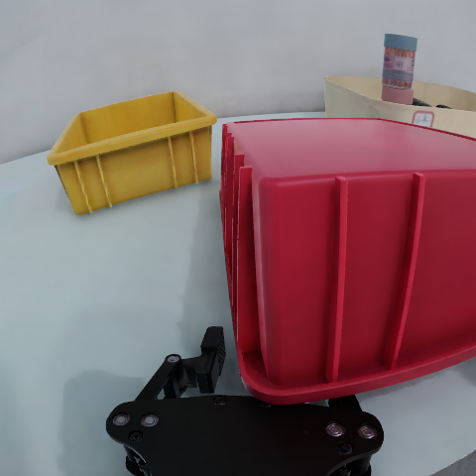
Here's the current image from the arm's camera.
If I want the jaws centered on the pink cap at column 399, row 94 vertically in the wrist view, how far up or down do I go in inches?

7.3 inches up

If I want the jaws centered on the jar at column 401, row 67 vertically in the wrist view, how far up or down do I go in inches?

8.9 inches up

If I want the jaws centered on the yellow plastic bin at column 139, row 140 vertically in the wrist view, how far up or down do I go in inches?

4.3 inches up

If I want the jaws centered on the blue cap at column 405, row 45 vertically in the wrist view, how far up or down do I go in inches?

10.1 inches up

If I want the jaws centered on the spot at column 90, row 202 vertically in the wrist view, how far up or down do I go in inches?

2.1 inches up

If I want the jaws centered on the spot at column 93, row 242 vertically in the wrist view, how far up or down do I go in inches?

0.9 inches up

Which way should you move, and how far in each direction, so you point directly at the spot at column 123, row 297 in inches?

3.8 inches to the left / 0.0 inches up

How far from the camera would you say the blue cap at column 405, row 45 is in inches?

14.1 inches

